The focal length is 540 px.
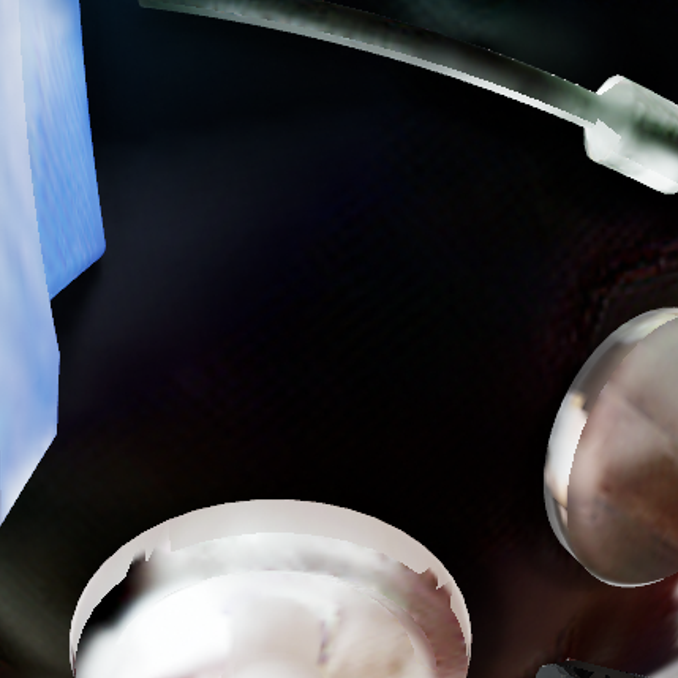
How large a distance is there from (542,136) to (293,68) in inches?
1.79

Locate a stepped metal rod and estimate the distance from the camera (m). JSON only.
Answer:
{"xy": [621, 144], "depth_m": 0.076}

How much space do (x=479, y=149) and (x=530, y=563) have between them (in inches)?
3.18

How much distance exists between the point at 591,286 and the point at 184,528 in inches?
3.23

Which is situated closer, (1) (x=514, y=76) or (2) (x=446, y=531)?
(1) (x=514, y=76)

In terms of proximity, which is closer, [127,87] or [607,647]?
[127,87]

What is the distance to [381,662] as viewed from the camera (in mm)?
83

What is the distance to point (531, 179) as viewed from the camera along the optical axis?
8.9 cm

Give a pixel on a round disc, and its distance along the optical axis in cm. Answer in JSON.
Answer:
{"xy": [623, 503], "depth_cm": 8.6}

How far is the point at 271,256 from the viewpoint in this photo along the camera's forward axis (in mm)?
85

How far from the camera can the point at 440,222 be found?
0.088 meters

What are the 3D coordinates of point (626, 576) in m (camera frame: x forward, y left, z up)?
(0.089, -0.057, -0.046)

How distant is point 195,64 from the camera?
0.257 feet

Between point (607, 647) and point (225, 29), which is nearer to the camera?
point (225, 29)

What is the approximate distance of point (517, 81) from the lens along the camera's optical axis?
76 mm

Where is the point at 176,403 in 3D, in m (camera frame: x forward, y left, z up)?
(0.086, 0.027, -0.011)

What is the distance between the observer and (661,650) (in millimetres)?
115

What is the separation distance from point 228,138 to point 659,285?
0.087m

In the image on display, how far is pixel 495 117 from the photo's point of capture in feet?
0.285
